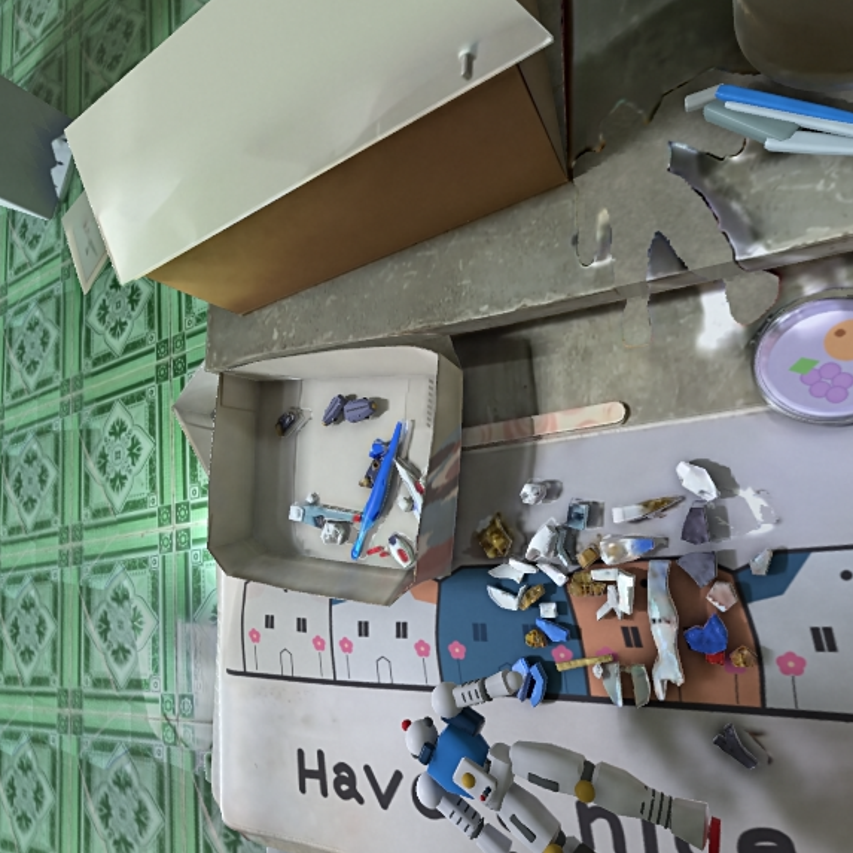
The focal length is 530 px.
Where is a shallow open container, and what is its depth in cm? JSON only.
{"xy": [299, 561], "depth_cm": 43.1}
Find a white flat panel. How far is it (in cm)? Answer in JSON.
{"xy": [173, 161], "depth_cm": 37.1}
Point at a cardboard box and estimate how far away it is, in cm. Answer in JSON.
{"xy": [369, 188], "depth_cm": 32.4}
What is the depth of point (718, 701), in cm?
29.8
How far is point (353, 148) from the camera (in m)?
0.288
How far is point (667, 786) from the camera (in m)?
0.305
